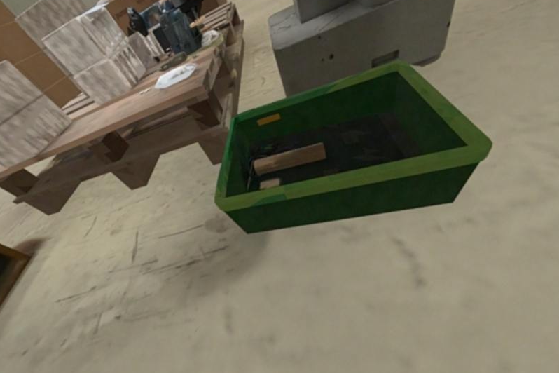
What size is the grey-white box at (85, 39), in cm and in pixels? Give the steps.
Real size ≈ 27.0 cm
Endpoints: (58, 58), (115, 21)
Size in the image = sqrt((115 - 58)^2 + (58 - 21)^2) = 68 px
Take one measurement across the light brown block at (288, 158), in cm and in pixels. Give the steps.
Real size ≈ 18.0 cm
Endpoints: (254, 167), (324, 150)
Size in the image = sqrt((324 - 254)^2 + (167 - 150)^2) = 72 px
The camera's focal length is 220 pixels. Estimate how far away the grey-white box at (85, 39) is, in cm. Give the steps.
Distance from the camera = focal length * real size / size in the image = 220 * 27.0 / 68 = 87.4 cm
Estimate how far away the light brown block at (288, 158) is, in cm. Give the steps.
Distance from the camera = focal length * real size / size in the image = 220 * 18.0 / 72 = 55.0 cm
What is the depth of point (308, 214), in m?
0.492
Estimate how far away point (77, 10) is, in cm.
102.2
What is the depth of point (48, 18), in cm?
93.2
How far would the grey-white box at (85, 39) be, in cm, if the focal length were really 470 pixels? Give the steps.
Distance from the camera = focal length * real size / size in the image = 470 * 27.0 / 68 = 186.6 cm
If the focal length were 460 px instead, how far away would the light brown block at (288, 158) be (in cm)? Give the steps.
Distance from the camera = focal length * real size / size in the image = 460 * 18.0 / 72 = 115.0 cm
